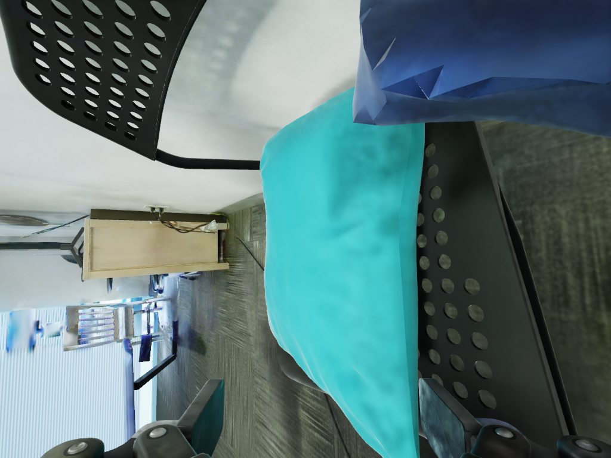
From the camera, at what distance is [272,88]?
0.476 meters

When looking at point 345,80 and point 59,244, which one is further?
point 59,244

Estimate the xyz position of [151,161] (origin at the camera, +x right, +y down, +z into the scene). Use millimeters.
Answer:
(-443, -193, 817)

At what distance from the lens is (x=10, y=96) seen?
1.547 feet

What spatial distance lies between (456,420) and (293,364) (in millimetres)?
390

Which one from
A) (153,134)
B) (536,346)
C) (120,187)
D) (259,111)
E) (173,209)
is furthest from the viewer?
(173,209)

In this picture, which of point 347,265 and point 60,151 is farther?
point 60,151

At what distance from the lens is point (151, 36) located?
233 mm

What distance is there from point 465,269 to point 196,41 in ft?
1.346

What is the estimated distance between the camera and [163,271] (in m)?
1.603

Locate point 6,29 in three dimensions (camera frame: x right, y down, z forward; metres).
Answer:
(-0.277, -0.185, 0.264)

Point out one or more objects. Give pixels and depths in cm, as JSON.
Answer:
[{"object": "teal cushion", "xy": [360, 216], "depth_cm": 21.7}, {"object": "dark flat panel", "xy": [8, 250], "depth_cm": 139.7}]

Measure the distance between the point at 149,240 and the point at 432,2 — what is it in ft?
5.882

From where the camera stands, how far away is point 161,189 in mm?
1160

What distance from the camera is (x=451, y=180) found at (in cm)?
25.8

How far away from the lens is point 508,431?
81mm

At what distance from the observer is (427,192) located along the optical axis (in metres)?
0.279

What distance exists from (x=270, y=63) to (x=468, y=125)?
296mm
